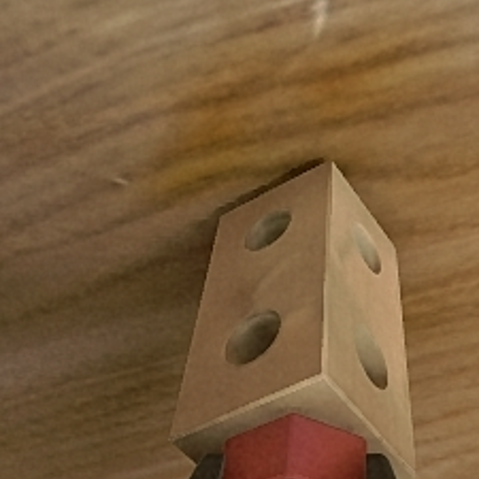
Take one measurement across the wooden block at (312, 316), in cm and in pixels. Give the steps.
Real span ≈ 4.0 cm
Opposite edges: (200, 306), (401, 325)
Span in the image = √((401 − 200)² + (325 − 306)²) = 202 px
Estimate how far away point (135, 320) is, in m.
0.20
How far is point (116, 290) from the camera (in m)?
0.19
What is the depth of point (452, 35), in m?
0.15
